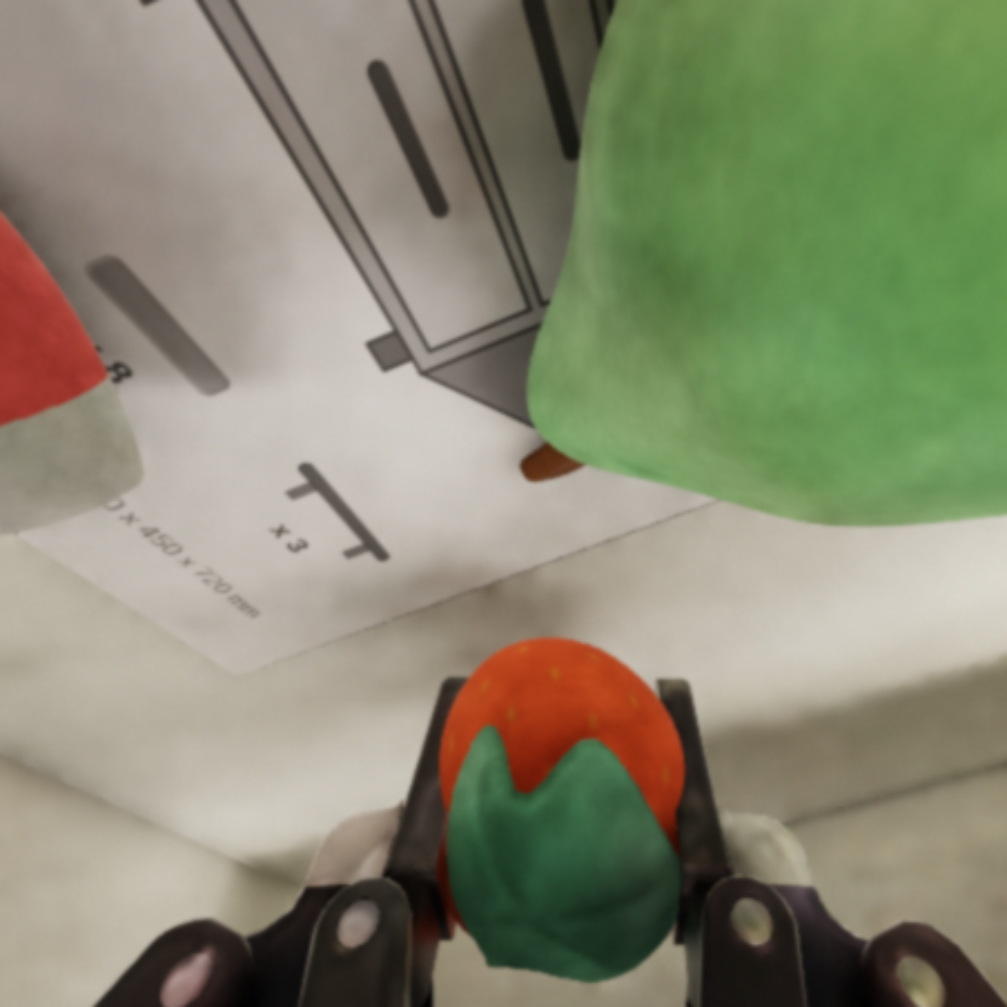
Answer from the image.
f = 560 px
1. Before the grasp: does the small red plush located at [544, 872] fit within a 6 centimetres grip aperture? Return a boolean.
True
